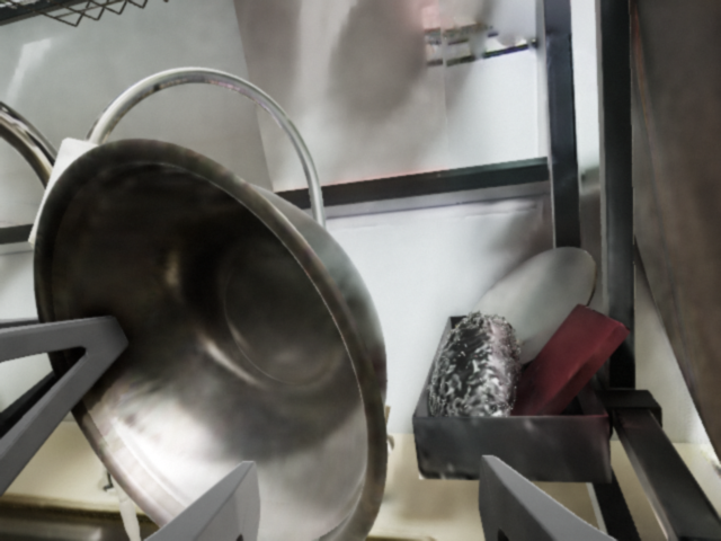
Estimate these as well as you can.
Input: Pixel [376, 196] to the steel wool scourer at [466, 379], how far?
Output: 220 millimeters
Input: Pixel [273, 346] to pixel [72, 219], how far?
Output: 90 millimeters
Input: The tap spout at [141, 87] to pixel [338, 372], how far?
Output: 185 millimeters
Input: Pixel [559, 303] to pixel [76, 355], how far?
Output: 290 millimeters
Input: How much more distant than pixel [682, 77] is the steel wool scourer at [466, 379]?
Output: 74 millimeters
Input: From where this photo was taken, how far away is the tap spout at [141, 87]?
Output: 253 millimeters
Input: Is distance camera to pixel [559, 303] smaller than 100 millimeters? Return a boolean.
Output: false
